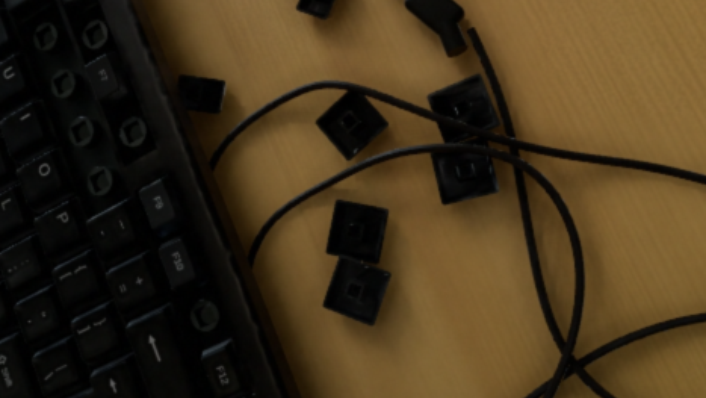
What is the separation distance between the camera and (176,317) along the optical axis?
232 mm

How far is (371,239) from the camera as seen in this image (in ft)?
0.768

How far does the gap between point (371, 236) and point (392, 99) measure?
4.5cm

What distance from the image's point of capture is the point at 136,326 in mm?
230

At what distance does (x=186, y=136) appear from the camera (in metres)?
0.234

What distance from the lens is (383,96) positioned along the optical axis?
22.5 centimetres

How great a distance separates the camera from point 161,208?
0.229 meters

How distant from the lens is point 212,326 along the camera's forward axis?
22.8cm

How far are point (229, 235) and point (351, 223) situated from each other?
0.040 m

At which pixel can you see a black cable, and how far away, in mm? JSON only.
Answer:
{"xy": [567, 370], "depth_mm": 214}

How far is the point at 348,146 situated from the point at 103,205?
0.088 metres

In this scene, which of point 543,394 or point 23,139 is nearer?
point 543,394

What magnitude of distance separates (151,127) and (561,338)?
146 millimetres

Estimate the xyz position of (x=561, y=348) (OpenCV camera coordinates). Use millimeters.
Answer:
(62, 44, 213)

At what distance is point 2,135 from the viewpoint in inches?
10.27

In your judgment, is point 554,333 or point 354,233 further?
point 354,233

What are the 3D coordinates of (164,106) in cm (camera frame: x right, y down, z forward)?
(-6.2, -3.0, 23.6)
